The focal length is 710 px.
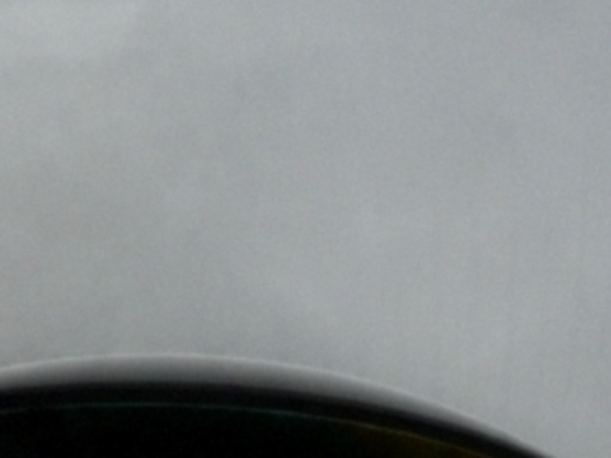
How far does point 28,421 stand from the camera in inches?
3.85

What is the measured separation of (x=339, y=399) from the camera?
0.190 feet

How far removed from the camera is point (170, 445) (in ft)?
0.377

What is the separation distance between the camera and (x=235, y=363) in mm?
65

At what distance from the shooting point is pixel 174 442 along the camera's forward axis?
0.114 m

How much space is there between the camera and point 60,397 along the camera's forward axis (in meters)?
0.054

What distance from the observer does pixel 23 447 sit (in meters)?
0.105
